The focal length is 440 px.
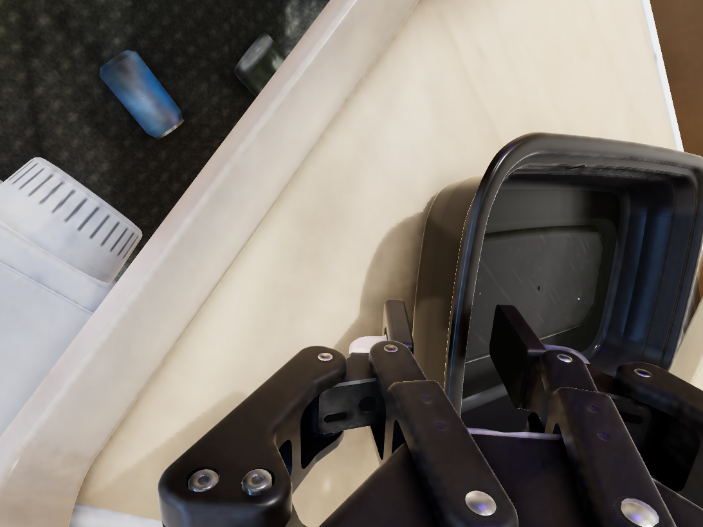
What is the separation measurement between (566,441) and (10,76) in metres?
0.81

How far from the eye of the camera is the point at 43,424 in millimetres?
115

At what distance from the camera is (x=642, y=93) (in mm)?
277

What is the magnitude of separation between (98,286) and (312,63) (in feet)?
0.47

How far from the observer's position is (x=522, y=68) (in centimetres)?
20.5

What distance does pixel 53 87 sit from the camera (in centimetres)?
66.4

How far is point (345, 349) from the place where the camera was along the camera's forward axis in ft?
0.57

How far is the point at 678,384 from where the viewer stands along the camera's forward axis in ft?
0.37

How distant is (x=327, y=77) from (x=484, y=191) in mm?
62

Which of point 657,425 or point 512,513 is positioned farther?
point 657,425

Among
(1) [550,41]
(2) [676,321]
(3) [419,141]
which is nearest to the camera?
(3) [419,141]

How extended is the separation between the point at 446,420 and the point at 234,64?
33.48 inches

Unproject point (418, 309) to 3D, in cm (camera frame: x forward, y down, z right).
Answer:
(18.6, 1.9, 2.8)

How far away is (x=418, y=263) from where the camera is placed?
7.47 inches

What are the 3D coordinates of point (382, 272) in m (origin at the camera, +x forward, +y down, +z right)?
(0.178, 0.004, 0.012)

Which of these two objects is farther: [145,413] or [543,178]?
[543,178]

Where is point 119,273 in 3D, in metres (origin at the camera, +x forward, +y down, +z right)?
(0.761, 0.018, -0.400)

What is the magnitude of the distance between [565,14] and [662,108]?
13.4 centimetres

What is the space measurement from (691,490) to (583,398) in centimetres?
3.8

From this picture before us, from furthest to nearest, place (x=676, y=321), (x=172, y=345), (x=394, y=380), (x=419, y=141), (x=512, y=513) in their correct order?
(x=676, y=321) → (x=419, y=141) → (x=172, y=345) → (x=394, y=380) → (x=512, y=513)

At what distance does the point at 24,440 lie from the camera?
0.11 m

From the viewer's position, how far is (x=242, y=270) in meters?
0.14

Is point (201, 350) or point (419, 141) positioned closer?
point (201, 350)
